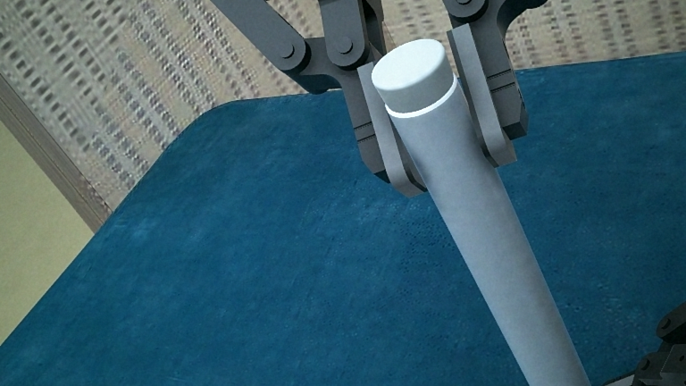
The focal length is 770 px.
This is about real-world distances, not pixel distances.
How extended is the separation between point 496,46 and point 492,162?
0.03 meters

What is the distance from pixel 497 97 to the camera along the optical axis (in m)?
0.21

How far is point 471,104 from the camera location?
0.21m

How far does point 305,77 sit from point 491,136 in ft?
0.21

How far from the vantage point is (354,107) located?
22.9 centimetres

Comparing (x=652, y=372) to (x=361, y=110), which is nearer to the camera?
(x=361, y=110)

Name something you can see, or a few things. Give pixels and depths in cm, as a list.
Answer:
- long tube (489, 247): 23.2 cm

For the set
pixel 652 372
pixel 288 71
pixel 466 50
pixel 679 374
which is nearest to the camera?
pixel 466 50

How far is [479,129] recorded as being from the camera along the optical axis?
0.21m

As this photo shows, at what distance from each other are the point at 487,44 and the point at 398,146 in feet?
0.12

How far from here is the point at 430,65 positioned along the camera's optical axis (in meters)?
0.20

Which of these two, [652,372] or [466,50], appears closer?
[466,50]

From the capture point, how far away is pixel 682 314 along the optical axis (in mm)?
302

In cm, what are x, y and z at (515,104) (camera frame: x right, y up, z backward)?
(4.7, 2.4, -21.1)

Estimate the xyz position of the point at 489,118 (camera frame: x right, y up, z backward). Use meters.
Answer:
(0.040, 0.020, -0.209)

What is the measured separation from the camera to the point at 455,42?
21.7 cm

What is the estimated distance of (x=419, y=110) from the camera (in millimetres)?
202
